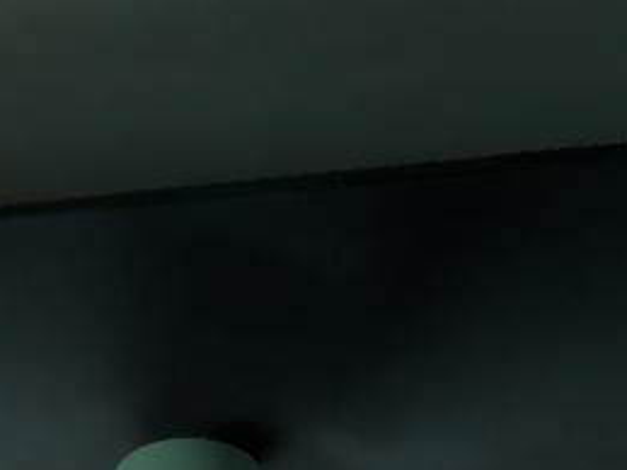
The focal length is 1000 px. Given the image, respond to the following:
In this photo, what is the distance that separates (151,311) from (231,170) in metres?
0.015

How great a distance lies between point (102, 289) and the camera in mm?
93

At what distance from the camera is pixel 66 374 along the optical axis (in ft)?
0.328

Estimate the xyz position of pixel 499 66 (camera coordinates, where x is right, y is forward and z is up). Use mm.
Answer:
(18, 104, 17)

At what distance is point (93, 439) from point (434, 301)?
1.58 inches

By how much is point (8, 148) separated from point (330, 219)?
0.119 ft

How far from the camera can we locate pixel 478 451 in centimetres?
10.8

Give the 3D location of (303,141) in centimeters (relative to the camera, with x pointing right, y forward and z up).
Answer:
(-0.1, 9.7, 0.9)

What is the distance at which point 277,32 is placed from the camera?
114 millimetres

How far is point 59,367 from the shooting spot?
0.326 ft

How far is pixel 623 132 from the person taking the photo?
0.093m

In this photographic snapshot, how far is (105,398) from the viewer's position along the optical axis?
102 mm

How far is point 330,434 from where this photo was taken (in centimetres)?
10.6

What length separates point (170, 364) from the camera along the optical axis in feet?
0.325

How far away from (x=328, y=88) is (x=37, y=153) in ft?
0.100

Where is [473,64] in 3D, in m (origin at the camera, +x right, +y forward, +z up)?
(0.016, 0.105, 0.017)
